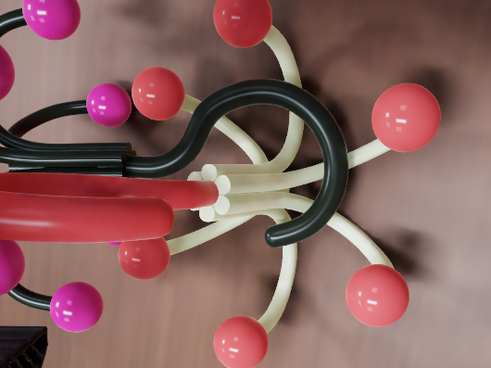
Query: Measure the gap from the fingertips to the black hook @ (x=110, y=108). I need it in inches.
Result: About 2.9 inches
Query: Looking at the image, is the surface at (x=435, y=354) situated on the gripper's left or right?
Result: Right
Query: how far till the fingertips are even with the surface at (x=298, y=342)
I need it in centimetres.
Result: About 4.4 centimetres
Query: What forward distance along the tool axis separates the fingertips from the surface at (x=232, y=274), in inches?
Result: About 2.3 inches
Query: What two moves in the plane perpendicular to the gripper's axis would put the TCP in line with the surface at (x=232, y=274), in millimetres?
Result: Right: 60 millimetres, down: 46 millimetres
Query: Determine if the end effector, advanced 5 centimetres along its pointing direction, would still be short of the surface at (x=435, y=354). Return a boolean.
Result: False
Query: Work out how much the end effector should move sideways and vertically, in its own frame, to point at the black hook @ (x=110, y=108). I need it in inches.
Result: Right: 0.2 inches, up: 1.0 inches
